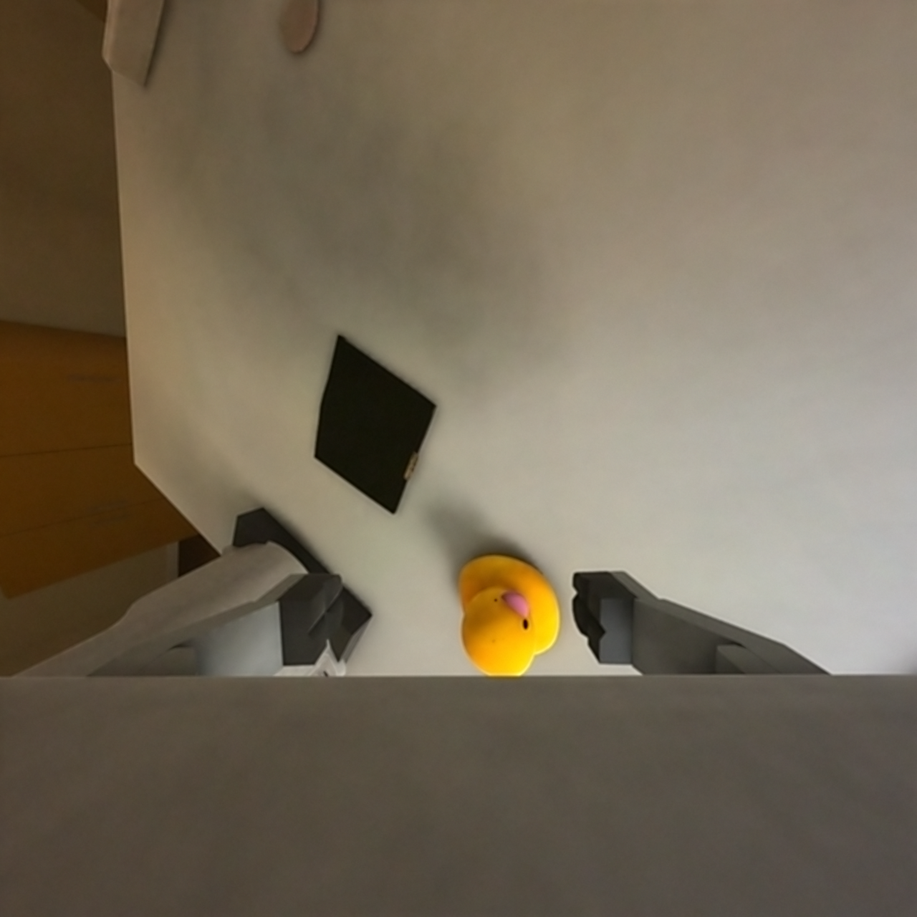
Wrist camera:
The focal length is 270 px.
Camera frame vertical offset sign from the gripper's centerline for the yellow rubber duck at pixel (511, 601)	Down
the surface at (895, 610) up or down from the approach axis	Down
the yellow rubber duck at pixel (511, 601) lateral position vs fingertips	2.7 centimeters to the right
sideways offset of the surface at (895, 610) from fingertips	18.5 centimeters to the right
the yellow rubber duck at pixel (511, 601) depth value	14.0 centimeters
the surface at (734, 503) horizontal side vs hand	Right
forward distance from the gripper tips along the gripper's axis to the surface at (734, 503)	4.4 centimeters
